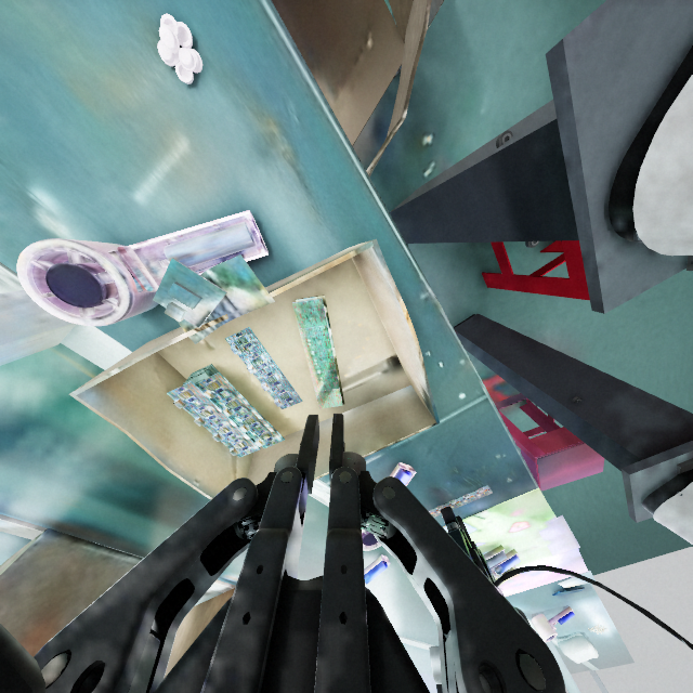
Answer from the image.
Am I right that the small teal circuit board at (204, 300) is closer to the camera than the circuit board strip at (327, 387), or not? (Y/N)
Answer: Y
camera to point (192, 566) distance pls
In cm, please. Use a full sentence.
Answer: From where the picture was taken, point (192, 566) is about 7.0 cm away.
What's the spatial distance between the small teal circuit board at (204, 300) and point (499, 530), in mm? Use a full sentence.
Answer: The 3D distance between the small teal circuit board at (204, 300) and point (499, 530) comes to 709 mm.
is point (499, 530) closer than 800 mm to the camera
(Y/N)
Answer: Y
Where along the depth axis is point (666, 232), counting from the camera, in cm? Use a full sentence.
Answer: The distance from the camera to point (666, 232) is 15.2 cm.
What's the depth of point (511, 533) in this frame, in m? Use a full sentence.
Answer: The z-distance from the camera to point (511, 533) is 0.477 m.
